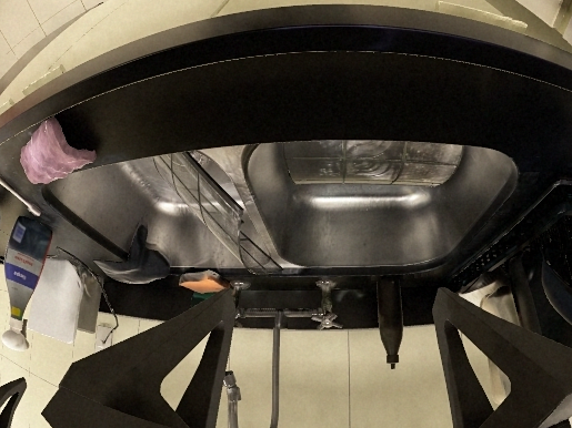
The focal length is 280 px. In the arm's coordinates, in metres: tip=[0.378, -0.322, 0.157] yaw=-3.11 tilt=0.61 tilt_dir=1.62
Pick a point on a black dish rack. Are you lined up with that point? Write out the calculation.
Black dish rack: pixel (564, 213)
Where the gripper would land, going straight down: (328, 82)
Offset right in the picture ~ 0.291 m
Offset up in the picture ~ -0.109 m
Picture right, in the arm's axes = (cos(yaw), sin(yaw)) = (cos(-3.11), sin(-3.11)) = (-1.000, -0.032)
Picture up, in the arm's axes = (-sin(yaw), cos(yaw)) = (0.032, -1.000)
Move = offset right * picture right + offset up * picture up = 0.291 * (-1.000, -0.032) + (-0.109) * (0.032, -1.000) = (-0.294, 0.100) m
New position = tip + move = (0.378, -0.322) + (-0.294, 0.100) = (0.084, -0.222) m
Length of the move = sqrt((-0.294)**2 + 0.100**2) = 0.311 m
Lined up (within 0.02 m)? 0.311 >= 0.02, so no
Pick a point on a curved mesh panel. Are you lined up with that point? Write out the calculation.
Curved mesh panel: pixel (213, 207)
Where the gripper would land, going straight down: (328, 82)
Offset right in the picture ~ -0.154 m
Offset up in the picture ~ -0.180 m
Picture right, in the arm's axes = (cos(yaw), sin(yaw)) = (cos(-3.11), sin(-3.11)) = (-1.000, -0.032)
Picture up, in the arm's axes = (-sin(yaw), cos(yaw)) = (0.032, -1.000)
Move = offset right * picture right + offset up * picture up = -0.154 * (-1.000, -0.032) + (-0.180) * (0.032, -1.000) = (0.148, 0.185) m
New position = tip + move = (0.378, -0.322) + (0.148, 0.185) = (0.526, -0.137) m
Length of the move = sqrt(0.148**2 + 0.185**2) = 0.237 m
Lined up (within 0.02 m)? 0.237 >= 0.02, so no
